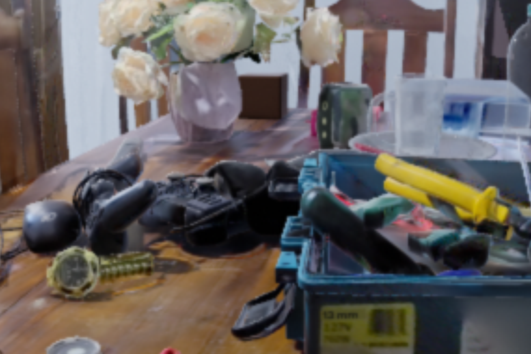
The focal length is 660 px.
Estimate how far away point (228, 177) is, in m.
0.685
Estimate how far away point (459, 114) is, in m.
1.193
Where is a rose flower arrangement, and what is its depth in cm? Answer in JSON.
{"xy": [217, 32], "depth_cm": 92.1}
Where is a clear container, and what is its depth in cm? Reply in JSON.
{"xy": [524, 94], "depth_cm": 98.1}
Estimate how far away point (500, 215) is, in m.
0.528
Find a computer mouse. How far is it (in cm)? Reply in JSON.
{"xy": [51, 220], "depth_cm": 63.8}
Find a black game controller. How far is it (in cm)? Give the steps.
Position in the image: (213, 211)
Edge pixels: (188, 240), (210, 179)
Size in pixels = √((210 − 188)² + (240 − 179)²) = 65 px
Real size ≈ 7.0 cm
Depth = focal length × real size / size in pixels = 660 × 7.0 / 65 = 71.1 cm
